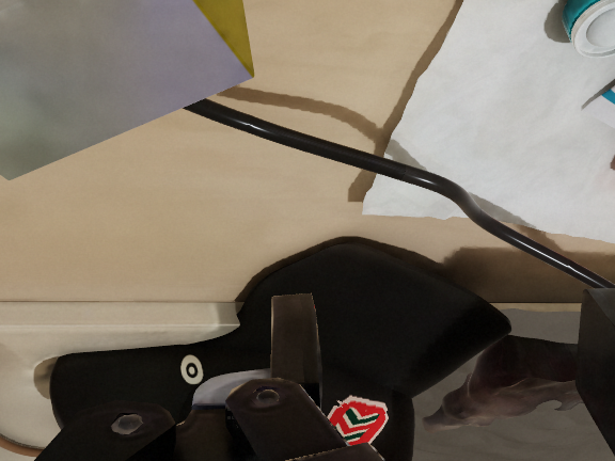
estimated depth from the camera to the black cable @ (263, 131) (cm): 31.2
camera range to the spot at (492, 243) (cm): 48.9
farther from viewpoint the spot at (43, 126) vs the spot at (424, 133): spot at (424, 133)
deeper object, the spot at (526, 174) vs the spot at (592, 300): spot at (526, 174)
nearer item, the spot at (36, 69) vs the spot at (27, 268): spot at (36, 69)
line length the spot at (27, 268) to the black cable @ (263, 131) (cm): 17.9
